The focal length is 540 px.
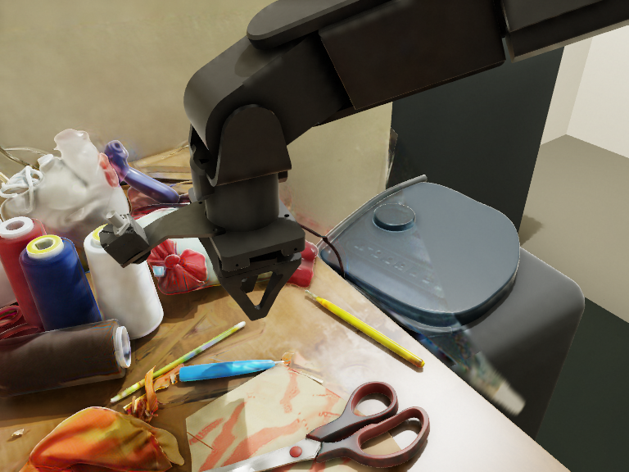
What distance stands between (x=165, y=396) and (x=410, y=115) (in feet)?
3.041

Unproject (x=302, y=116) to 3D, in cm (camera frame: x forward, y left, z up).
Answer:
(36.4, 0.8, 8.1)

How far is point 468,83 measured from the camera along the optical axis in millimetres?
1292

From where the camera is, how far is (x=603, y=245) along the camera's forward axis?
188.2cm

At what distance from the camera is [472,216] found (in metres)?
0.843

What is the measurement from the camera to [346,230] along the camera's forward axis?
2.679 ft

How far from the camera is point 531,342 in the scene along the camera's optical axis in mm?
704

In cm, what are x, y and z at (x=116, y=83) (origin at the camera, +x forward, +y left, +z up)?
(79.6, 29.3, 22.5)

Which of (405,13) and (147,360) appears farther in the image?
(147,360)

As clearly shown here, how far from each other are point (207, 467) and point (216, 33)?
2.176 ft

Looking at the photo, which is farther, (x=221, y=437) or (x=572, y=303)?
(x=572, y=303)

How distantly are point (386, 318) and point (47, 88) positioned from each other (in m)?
0.562

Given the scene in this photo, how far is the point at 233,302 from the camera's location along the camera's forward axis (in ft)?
1.897

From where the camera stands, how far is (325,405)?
1.535 ft

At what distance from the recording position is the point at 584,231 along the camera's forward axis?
1952 mm

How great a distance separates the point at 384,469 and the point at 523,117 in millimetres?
1310

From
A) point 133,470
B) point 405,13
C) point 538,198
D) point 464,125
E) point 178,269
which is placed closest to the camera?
point 405,13
